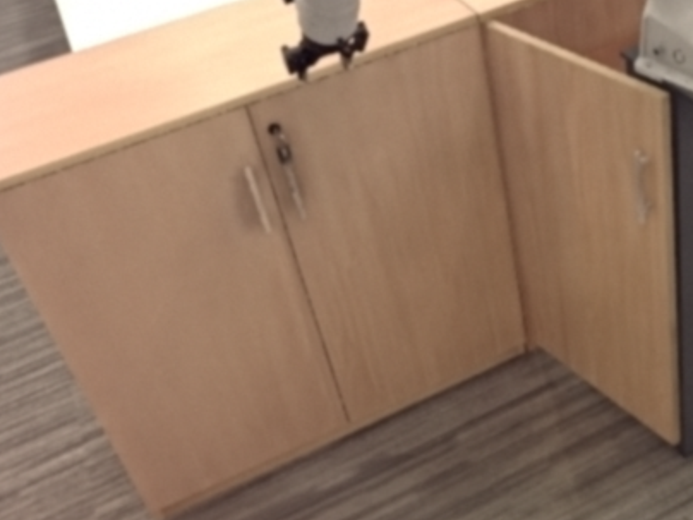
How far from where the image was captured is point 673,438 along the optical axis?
73.36 inches

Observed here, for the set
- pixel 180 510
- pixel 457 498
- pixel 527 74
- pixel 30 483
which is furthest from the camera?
pixel 30 483

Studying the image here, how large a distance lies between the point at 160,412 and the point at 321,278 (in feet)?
1.335

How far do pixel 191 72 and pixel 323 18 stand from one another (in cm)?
49.3

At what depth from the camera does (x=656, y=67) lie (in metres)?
1.387

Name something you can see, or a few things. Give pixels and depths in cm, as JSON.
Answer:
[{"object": "cabinet door", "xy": [213, 325], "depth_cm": 185.7}]

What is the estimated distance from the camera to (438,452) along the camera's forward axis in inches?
81.55

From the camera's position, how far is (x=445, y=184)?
73.23 inches

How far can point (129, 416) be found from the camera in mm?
1907

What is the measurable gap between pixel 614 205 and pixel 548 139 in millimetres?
177

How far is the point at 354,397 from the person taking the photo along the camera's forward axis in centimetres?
208.7

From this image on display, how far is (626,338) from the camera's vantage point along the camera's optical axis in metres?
1.819

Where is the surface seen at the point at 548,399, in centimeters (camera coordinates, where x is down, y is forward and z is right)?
(30.9, 210.8, 45.0)

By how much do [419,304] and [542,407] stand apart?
0.374m

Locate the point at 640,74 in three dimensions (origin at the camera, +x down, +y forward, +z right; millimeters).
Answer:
(-293, 1451, 465)

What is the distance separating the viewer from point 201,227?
173.0 cm

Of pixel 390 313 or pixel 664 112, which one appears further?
pixel 390 313

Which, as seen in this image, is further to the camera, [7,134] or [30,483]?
[30,483]
